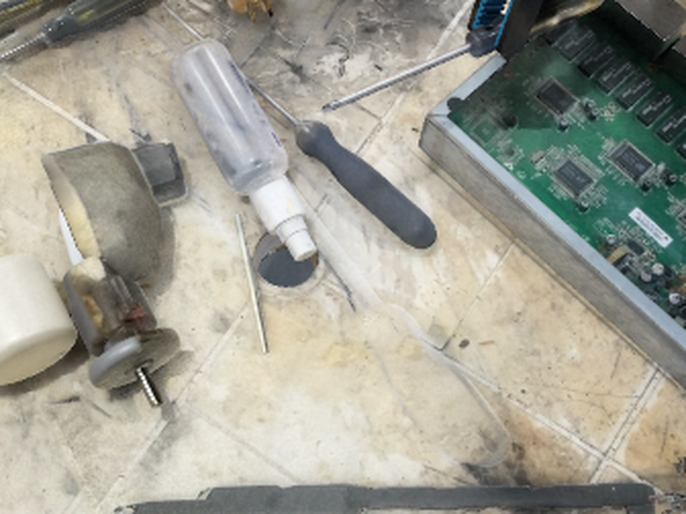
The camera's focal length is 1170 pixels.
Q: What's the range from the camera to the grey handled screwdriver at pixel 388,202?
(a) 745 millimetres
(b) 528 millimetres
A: (a)
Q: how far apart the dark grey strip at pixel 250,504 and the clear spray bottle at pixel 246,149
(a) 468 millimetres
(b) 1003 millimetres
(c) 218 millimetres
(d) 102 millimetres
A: (c)
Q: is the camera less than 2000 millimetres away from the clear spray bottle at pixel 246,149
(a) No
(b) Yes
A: (b)
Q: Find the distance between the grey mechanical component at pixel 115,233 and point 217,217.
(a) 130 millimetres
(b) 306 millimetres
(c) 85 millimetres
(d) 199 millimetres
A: (c)
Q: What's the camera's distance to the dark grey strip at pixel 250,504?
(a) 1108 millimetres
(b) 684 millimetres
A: (b)
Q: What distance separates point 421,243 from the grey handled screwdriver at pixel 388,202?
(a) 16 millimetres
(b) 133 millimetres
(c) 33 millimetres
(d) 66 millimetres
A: (c)
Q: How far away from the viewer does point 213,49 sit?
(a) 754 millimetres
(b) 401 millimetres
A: (a)
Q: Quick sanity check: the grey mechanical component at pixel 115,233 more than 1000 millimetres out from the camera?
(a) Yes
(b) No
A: (b)
